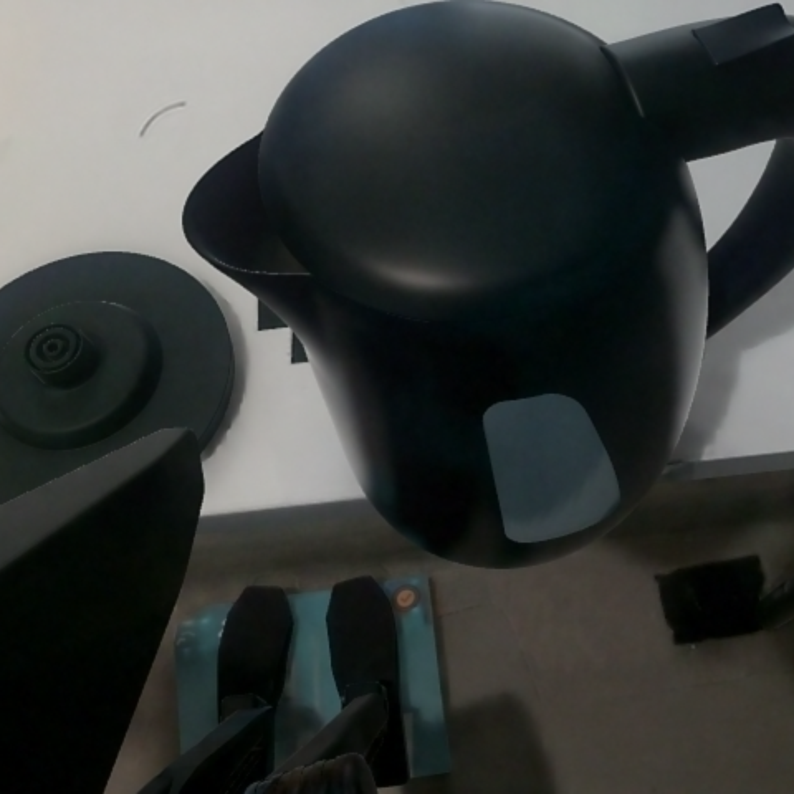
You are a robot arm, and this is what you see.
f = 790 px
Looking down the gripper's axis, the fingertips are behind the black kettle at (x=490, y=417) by 10.5cm.
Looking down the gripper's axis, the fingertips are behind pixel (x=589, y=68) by 13.2cm.
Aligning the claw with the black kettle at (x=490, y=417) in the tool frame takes 0.6cm right and 4.6cm down.
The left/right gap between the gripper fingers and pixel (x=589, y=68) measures 3.5cm right.
